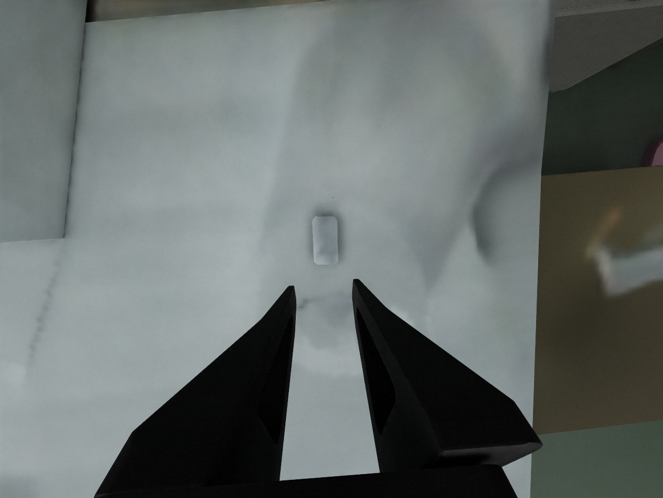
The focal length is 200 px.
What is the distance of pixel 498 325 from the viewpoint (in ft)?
0.58

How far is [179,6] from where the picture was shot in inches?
5.37

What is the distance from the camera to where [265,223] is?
0.510ft

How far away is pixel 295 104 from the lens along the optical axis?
14.4 cm

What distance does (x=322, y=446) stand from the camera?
18.8 centimetres

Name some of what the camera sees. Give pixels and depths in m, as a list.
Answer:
- small grey rectangular block (326,235): 0.152 m

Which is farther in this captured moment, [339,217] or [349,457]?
[349,457]

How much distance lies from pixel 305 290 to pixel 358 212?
7.7cm

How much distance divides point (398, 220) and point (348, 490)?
0.15m

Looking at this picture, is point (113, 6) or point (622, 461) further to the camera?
point (622, 461)

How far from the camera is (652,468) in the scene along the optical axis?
0.68m

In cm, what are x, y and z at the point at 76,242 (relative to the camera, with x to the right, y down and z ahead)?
(-19.6, -0.5, 15.2)

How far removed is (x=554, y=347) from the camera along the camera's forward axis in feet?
1.34

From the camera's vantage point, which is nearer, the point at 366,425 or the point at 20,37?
the point at 20,37

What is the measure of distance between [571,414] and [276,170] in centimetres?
76.5

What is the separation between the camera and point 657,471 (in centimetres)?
68.0

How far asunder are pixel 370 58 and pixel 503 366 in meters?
0.28

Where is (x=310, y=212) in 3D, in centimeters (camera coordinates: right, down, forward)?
(-1.6, -2.9, 15.5)
